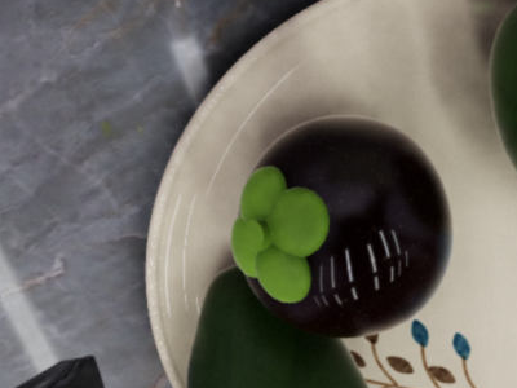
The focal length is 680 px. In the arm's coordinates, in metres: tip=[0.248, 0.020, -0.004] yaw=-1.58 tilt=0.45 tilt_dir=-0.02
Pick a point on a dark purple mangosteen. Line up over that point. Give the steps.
Dark purple mangosteen: pixel (300, 241)
Where the gripper would land: (329, 224)
Error right in the image ≈ -0.007 m
Error up in the image ≈ -0.003 m
Image right, in the arm's axes = (cos(yaw), sin(yaw)) = (cos(-1.58), sin(-1.58)) = (-0.009, -1.000)
Image up, in the arm's axes = (-sin(yaw), cos(yaw)) = (1.000, -0.009)
Move = error right * image right + error up * image up = -0.007 * (-0.009, -1.000) + (-0.003) * (1.000, -0.009) = (-0.003, 0.007) m
Target = tip + move = (0.248, 0.020) + (-0.003, 0.007) = (0.245, 0.027) m
Length of the move = sqrt((-0.003)^2 + 0.007^2) = 0.008 m
Lined up before moving (within 0.02 m)? 0.008 < 0.02, so yes
